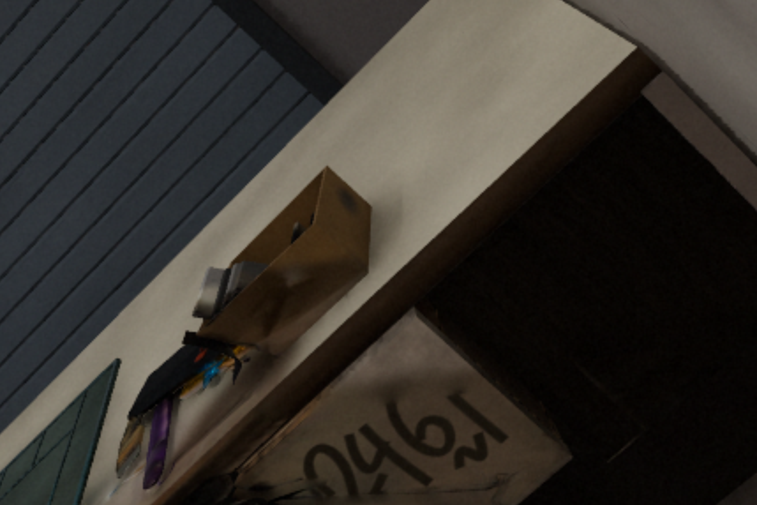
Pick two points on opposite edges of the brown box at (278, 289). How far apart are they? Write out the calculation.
Real span ≈ 16.7 cm
Opposite edges: (218, 351), (365, 200)
Apparent span = √((365 - 218)² + (351 - 200)²) = 211 px
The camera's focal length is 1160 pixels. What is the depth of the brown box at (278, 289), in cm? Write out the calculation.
Distance from the camera = focal length · real span / apparent span = 1160 · 16.7 / 211 = 91.8 cm
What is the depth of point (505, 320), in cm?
79.8
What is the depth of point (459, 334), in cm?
83.8
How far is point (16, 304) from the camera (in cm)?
292.5
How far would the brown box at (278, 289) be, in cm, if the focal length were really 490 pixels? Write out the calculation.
Distance from the camera = focal length · real span / apparent span = 490 · 16.7 / 211 = 38.8 cm
